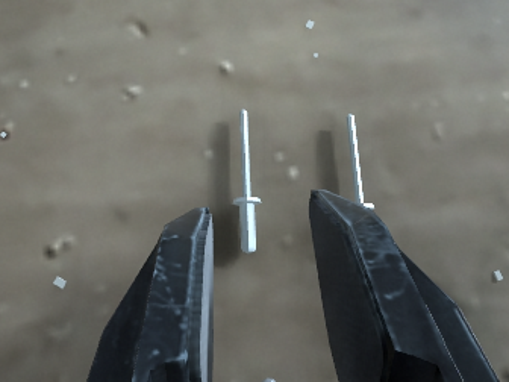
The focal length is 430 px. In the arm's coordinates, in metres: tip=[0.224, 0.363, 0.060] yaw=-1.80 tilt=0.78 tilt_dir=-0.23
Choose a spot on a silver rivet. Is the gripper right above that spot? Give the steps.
Silver rivet: pixel (244, 208)
Spot straight below the gripper: (255, 217)
Offset right in the image ≈ -0.003 m
Offset up in the image ≈ 0.001 m
Image right, in the arm's axes = (cos(yaw), sin(yaw)) = (cos(-1.80), sin(-1.80)) = (-0.227, -0.974)
Image up, in the arm's axes = (-sin(yaw), cos(yaw)) = (0.974, -0.227)
Move = offset right * image right + offset up * image up = -0.003 * (-0.227, -0.974) + 0.001 * (0.974, -0.227) = (0.002, 0.003) m
Goal = tip + move = (0.224, 0.363) + (0.002, 0.003) = (0.226, 0.366) m
Distance to move = sqrt(0.002^2 + 0.003^2) = 0.004 m
Lined up (within 0.02 m)? 0.004 < 0.02, so yes
